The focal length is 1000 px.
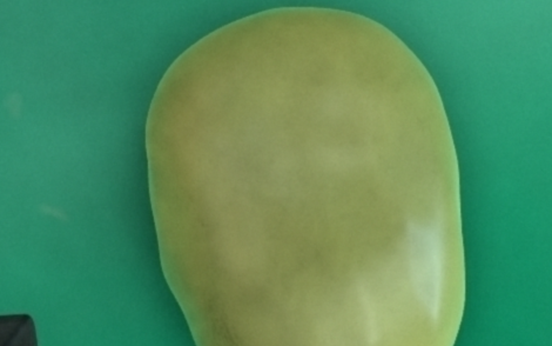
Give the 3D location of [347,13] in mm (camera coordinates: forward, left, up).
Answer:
(138, -10, 22)

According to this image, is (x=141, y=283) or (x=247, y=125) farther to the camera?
(x=141, y=283)

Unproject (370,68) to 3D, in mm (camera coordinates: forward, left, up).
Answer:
(130, -12, 14)

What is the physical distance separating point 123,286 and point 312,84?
5.7 centimetres

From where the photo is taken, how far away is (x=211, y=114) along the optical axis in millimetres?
128

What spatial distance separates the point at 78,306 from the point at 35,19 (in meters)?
0.048

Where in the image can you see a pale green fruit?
(301, 220)

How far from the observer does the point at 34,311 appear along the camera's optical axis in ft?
0.541

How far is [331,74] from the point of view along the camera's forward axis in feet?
0.422

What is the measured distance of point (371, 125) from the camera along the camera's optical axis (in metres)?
0.127

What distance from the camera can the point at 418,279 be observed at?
128 millimetres

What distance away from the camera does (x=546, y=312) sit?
16.7 cm

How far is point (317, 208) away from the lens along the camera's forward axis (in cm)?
12.4

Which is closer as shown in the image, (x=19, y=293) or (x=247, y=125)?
(x=247, y=125)

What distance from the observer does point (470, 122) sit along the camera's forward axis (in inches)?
6.67

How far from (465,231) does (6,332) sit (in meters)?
0.091
